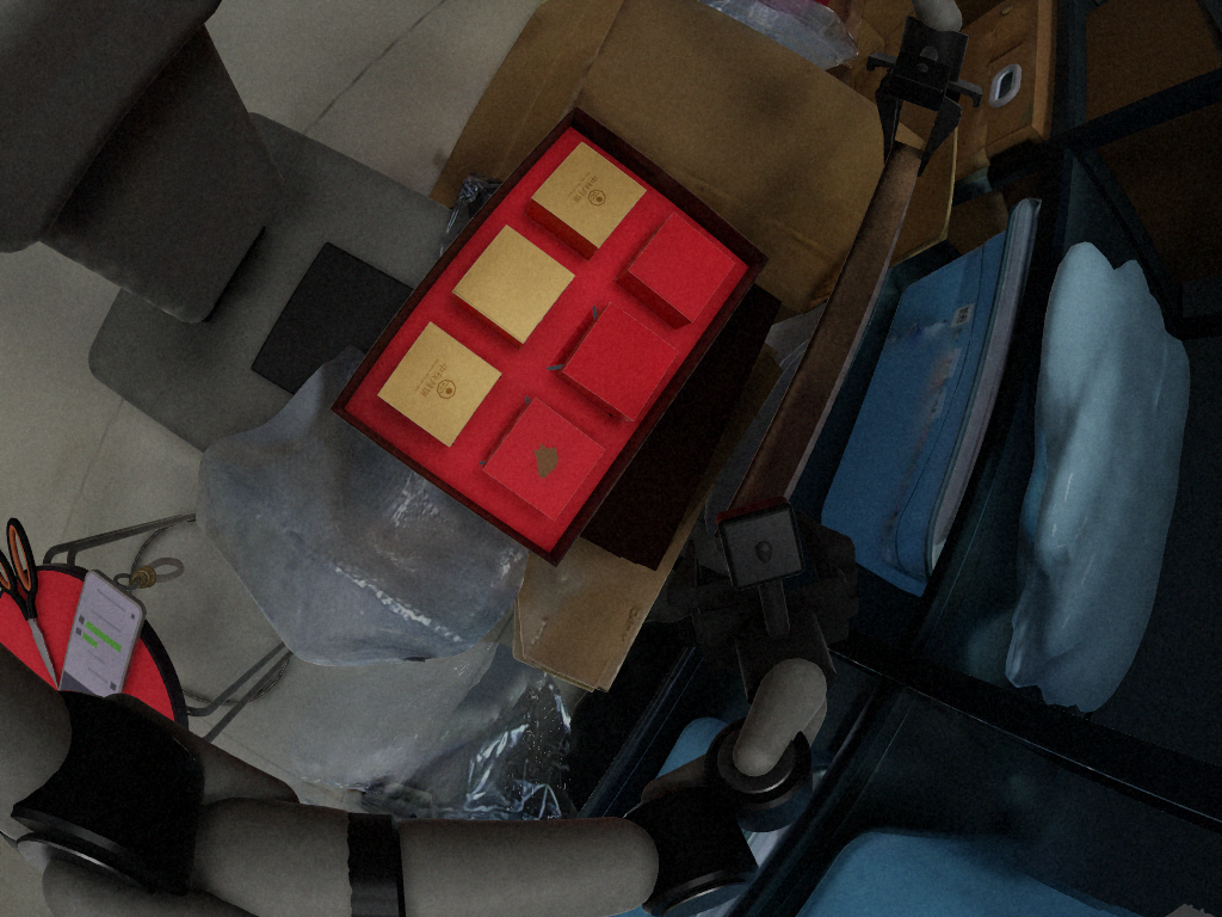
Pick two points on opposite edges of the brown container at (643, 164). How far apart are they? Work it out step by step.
Real size ≈ 27.1 cm
Endpoints: (444, 252), (666, 408)
Size in pixels = √((666 - 444)² + (408 - 252)²) = 271 px
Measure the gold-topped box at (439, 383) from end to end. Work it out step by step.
Real size ≈ 8.0 cm
Endpoints: (413, 421), (466, 347)
Size in pixels = √((466 - 413)² + (421 - 347)²) = 91 px
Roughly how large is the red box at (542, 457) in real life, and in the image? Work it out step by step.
Real size ≈ 8.1 cm
Endpoints: (507, 432), (580, 484)
Size in pixels = √((580 - 507)² + (484 - 432)²) = 90 px
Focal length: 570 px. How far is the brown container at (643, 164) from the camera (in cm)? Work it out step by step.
Depth = focal length × real size / size in pixels = 570 × 27.1 / 271 = 57.0 cm
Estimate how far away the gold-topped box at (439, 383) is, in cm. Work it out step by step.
Depth = focal length × real size / size in pixels = 570 × 8.0 / 91 = 50.1 cm
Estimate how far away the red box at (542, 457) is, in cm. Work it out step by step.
Depth = focal length × real size / size in pixels = 570 × 8.1 / 90 = 51.3 cm
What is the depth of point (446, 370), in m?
0.49
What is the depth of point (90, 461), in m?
0.73
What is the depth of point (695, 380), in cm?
61.8
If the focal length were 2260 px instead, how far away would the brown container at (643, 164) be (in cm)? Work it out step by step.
Depth = focal length × real size / size in pixels = 2260 × 27.1 / 271 = 226.0 cm
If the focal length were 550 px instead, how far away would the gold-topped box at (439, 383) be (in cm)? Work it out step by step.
Depth = focal length × real size / size in pixels = 550 × 8.0 / 91 = 48.4 cm
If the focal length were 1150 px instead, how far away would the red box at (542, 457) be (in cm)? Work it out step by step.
Depth = focal length × real size / size in pixels = 1150 × 8.1 / 90 = 103.5 cm
